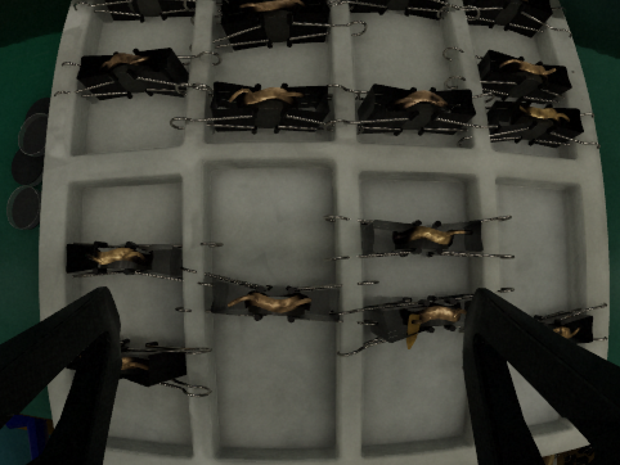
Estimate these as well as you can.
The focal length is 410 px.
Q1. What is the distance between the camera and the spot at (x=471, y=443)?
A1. 25.8 cm

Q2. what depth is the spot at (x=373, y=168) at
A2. 27.2 cm

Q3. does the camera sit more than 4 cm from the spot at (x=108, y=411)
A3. yes

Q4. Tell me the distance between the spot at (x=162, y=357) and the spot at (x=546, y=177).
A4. 30.6 cm

